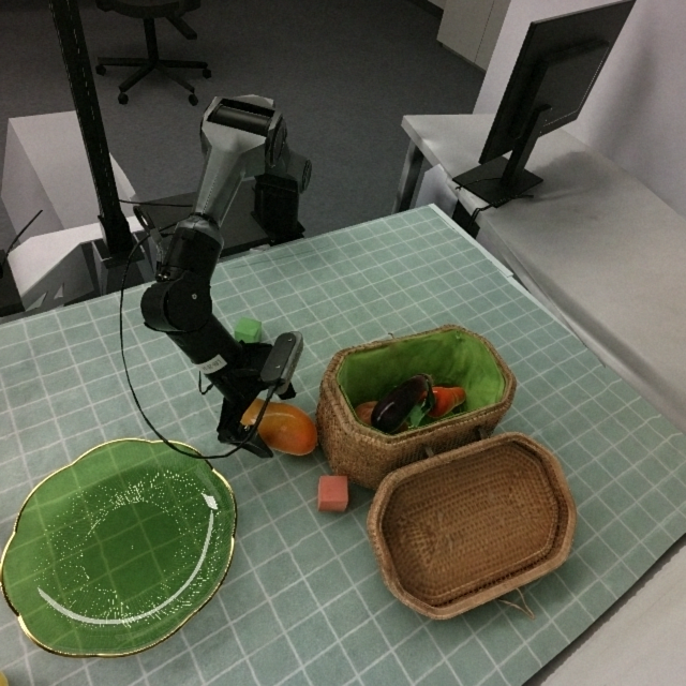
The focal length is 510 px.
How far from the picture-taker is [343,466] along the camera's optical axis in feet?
2.205

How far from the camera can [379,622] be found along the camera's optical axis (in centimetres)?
59.3

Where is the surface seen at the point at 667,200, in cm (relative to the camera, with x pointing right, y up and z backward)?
(87.9, 38.5, -137.9)

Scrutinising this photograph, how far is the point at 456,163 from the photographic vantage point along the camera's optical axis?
132.5 cm

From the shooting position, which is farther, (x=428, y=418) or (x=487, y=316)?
(x=487, y=316)

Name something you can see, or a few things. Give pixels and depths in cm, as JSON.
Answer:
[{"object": "green plate", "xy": [98, 518], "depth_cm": 61.8}, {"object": "red block", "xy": [336, 486], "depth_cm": 65.8}, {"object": "screen", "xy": [542, 92], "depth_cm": 110.5}, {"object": "brown wicker basket", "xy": [437, 477], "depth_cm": 64.5}, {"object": "red carrot", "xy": [442, 404], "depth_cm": 68.9}, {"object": "purple eggplant", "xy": [407, 397], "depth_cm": 67.5}]

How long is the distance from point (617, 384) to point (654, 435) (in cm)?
10.5

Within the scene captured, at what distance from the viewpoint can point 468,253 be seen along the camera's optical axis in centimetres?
108.1

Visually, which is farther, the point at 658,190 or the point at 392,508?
the point at 658,190

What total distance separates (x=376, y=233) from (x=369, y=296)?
0.196 m

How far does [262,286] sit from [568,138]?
3.724 ft

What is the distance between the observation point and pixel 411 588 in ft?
1.972

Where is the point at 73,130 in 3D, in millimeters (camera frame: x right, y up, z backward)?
(-662, 522, -1249)

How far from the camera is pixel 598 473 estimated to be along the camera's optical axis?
770mm

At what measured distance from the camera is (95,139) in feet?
2.591

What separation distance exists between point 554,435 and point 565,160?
953 mm

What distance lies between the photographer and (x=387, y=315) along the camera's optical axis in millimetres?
924
